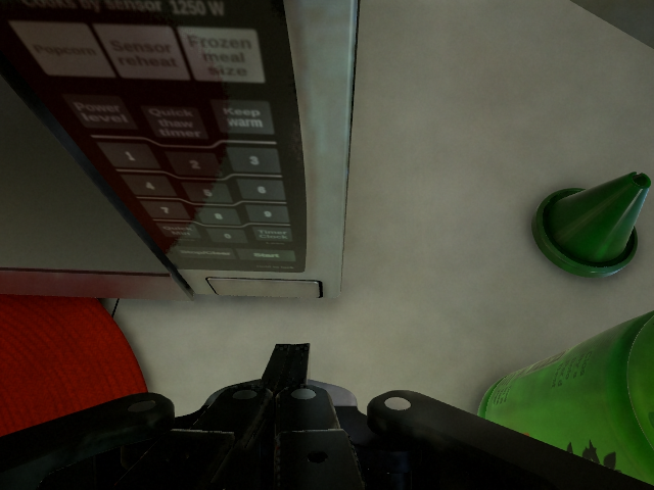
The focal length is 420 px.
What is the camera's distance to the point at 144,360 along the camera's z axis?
272 mm

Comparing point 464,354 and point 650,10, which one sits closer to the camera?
point 464,354

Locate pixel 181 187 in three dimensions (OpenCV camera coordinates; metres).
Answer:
(-0.054, -0.021, 0.157)

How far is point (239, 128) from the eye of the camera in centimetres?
12.7

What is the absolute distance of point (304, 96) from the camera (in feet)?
0.377

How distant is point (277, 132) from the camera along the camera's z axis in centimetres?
12.8

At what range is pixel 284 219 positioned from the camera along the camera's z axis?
0.576 feet

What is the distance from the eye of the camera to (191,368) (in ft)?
0.885

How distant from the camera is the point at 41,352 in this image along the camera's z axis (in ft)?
0.891

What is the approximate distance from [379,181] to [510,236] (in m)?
0.106

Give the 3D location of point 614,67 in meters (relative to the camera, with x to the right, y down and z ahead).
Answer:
(0.264, -0.163, 0.390)

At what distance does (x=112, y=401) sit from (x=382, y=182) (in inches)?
10.87

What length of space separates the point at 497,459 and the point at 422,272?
0.239 m

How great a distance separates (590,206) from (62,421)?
29.9cm

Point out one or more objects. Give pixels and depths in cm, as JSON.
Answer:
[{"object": "green cone funnel", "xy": [567, 214], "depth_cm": 28.9}]

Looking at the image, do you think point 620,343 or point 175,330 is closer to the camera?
point 620,343

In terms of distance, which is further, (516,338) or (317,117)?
(516,338)

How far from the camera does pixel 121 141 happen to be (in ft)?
0.442
